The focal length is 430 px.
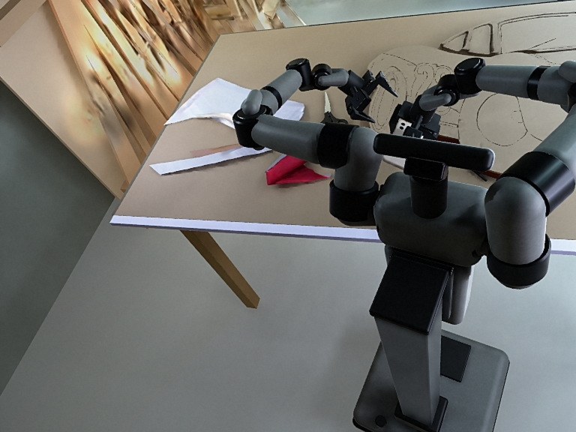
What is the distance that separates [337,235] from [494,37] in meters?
0.87

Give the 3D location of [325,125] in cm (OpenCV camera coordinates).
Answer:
(7.0, -17.0, 79.9)

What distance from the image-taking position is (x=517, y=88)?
2.732ft

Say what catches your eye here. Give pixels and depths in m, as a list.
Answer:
- white sheet (227,96): 1.658 m
- red cloth (291,166): 1.322 m

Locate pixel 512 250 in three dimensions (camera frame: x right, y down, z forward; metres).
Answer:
(0.348, 0.053, 0.659)

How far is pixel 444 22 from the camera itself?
1560mm

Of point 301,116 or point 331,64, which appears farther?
point 331,64

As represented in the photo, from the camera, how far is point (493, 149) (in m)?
1.15

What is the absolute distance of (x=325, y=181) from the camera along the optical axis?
4.210 ft

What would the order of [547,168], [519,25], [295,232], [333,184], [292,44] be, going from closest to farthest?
[547,168]
[333,184]
[295,232]
[519,25]
[292,44]

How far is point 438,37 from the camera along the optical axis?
4.992ft

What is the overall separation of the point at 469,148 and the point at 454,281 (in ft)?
1.04

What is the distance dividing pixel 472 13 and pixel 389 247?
114.5 centimetres

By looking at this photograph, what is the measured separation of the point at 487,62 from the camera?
1343 mm

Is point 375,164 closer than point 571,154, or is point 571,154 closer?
point 571,154

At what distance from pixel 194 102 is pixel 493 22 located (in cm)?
111.4

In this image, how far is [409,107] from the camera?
1087 millimetres

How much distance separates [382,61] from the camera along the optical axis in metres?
1.49
